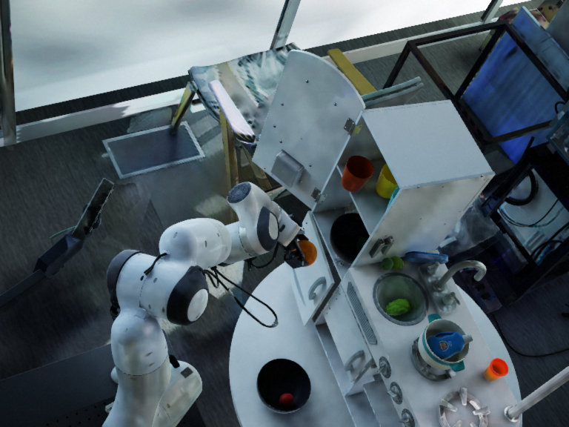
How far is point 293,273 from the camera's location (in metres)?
2.458

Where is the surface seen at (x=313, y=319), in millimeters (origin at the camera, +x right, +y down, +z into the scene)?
(94, 341, 2424)

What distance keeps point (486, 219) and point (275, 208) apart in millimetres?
1963

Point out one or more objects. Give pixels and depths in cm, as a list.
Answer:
- blue sponge (444, 259): 213.5 cm
- black bowl (274, 373): 235.3 cm
- sink basin (415, 292): 214.4 cm

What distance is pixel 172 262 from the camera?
149.7 centimetres

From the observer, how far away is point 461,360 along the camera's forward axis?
1931 mm

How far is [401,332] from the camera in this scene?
203.3 centimetres

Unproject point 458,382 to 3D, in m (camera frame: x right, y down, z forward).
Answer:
(0.463, 0.447, 1.992)

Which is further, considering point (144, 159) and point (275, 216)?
point (144, 159)

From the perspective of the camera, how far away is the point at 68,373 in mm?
2041

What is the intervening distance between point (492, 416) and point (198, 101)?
205.1cm

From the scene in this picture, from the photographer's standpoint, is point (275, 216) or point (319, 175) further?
point (319, 175)

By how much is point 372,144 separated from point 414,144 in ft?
0.631

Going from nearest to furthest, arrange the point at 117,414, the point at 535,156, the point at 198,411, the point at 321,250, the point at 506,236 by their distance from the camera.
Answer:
the point at 117,414 < the point at 198,411 < the point at 321,250 < the point at 535,156 < the point at 506,236

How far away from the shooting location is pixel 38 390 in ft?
6.543

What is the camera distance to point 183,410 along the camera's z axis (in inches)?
65.55

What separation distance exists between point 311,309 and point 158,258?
3.055 feet

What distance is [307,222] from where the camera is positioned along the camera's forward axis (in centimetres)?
231.0
